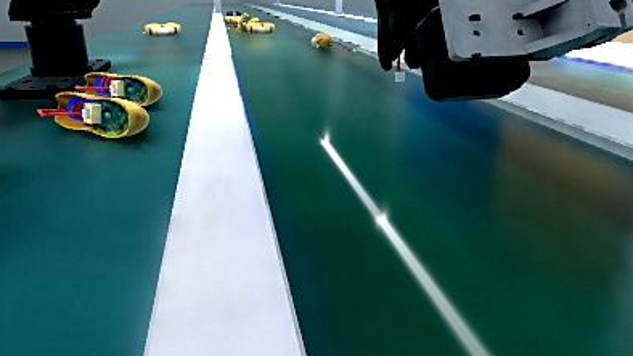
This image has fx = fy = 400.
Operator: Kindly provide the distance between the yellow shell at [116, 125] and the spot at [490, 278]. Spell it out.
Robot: Two hundred fifty-nine millimetres
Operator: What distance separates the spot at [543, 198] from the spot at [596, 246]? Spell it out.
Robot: Forty-nine millimetres
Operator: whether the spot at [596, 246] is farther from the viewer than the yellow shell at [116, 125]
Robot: No
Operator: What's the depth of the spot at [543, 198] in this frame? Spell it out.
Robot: Two hundred fifty-five millimetres
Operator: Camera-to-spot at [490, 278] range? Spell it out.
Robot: One hundred eighty-four millimetres
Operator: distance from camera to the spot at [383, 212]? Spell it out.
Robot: Two hundred thirty millimetres
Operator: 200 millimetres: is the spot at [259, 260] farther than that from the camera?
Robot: No
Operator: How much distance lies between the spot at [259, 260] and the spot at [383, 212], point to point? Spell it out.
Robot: Ninety millimetres
